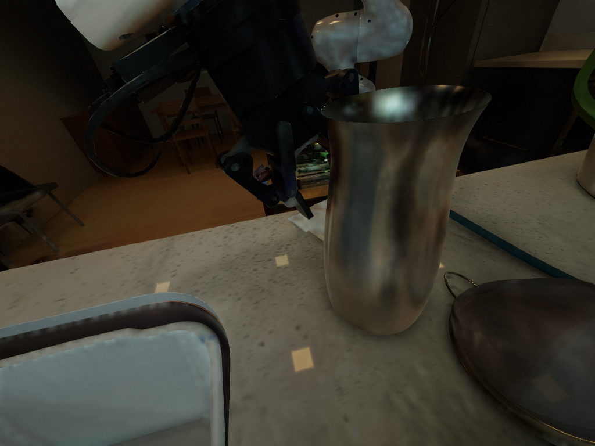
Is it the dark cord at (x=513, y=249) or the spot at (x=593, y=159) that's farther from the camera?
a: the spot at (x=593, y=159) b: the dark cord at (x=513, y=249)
a
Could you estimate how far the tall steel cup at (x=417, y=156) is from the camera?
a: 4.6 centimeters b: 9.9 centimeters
b
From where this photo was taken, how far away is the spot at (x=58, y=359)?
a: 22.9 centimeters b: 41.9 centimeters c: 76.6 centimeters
a
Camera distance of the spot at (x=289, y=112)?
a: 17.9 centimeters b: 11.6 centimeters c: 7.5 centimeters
a
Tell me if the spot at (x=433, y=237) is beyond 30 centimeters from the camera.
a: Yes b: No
b
